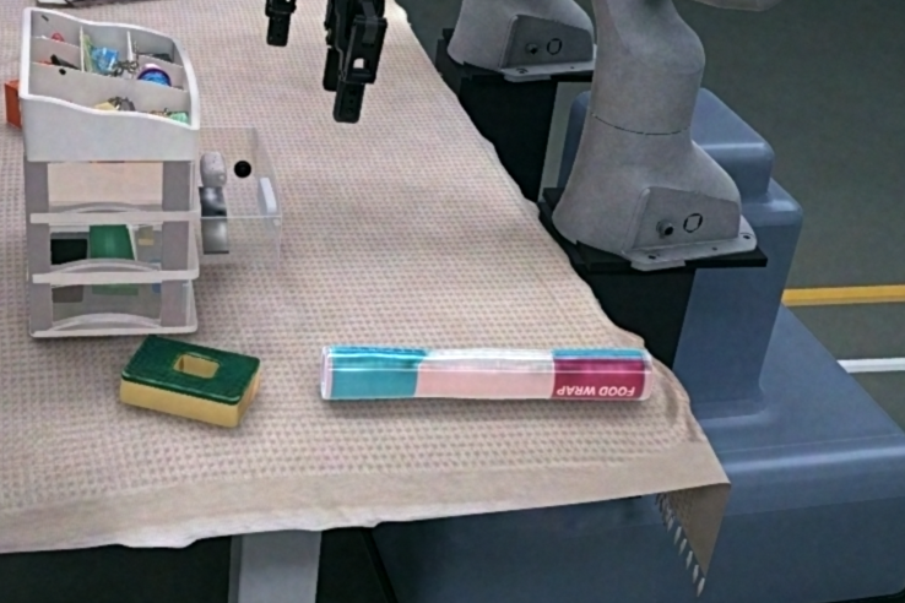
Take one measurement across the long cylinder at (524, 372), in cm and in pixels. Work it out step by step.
Physical size ≈ 30.0 cm
Edge pixels: (320, 372), (653, 372)
Apparent size = 653 − 320 = 333 px
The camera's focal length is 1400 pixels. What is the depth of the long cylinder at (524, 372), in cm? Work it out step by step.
Depth = focal length × physical size / apparent size = 1400 × 30.0 / 333 = 126.1 cm
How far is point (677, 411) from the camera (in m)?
1.27
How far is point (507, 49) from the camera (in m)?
1.90
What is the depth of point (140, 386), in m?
1.20
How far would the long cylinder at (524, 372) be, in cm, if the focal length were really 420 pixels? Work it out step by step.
Depth = focal length × physical size / apparent size = 420 × 30.0 / 333 = 37.8 cm
